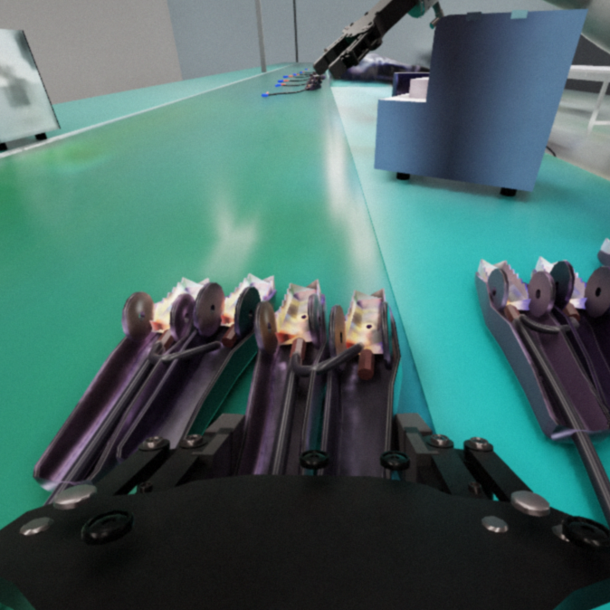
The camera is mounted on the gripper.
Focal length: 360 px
Question: What lateral offset do the fingertips have to make up to be aligned with the screw feeder box located at <491, 69> (cm)? Roughly is fine. Use a full sentence.
Answer: The side offset from the fingertips to the screw feeder box located at <491, 69> works out to 14 cm right.

Question: The dark purple clamp located at <575, 331> is to the right of the end effector, true? (Y/N)
Answer: Y

Question: How far above or below the gripper's pointing line does the screw feeder box located at <491, 69> sit in the in-hand camera (cm)? Roughly is fine. Use a full sentence.
Answer: From the hand camera's perspective, the screw feeder box located at <491, 69> is offset from the gripper centerline by 25 cm up.

Question: Project the fingertip-to-dark purple clamp located at <575, 331> vector onto the approach axis: how long is it (cm)? Roughly is fine. Use a full sentence.
Answer: Counting only the direction the gripper points, the dark purple clamp located at <575, 331> is ahead of the jaw tips by 4 cm.

Question: What distance along the pointing axis separates the jaws from the screw feeder box located at <491, 69> (cm)? Roughly is fine. Use a full sentence.
Answer: The forward distance from the fingertips along the gripper's axis to the screw feeder box located at <491, 69> is 19 cm.

